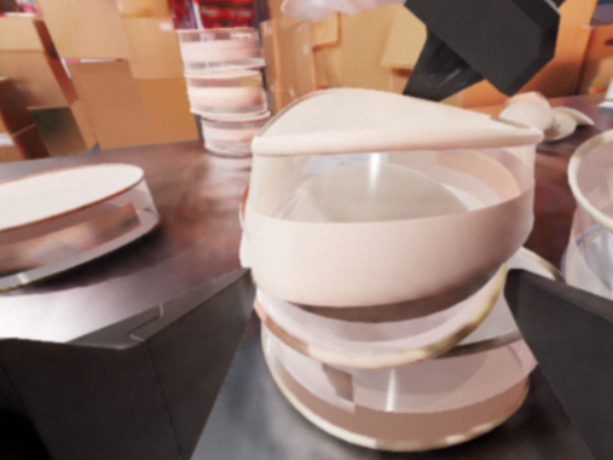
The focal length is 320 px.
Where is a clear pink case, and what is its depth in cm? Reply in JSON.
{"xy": [376, 206], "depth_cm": 8.0}
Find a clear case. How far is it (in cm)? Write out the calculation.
Pixel: (206, 45)
Edge pixels: (180, 52), (262, 48)
Size in pixels = √((262 − 180)² + (52 − 48)²) = 82 px
Real size ≈ 13.5 cm
Distance = focal length × real size ÷ size in pixels = 320 × 13.5 ÷ 82 = 52.7 cm
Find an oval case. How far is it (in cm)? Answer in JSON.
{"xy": [25, 235], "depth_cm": 22.5}
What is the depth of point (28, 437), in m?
0.04
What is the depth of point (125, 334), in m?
0.06
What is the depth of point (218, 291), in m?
0.09
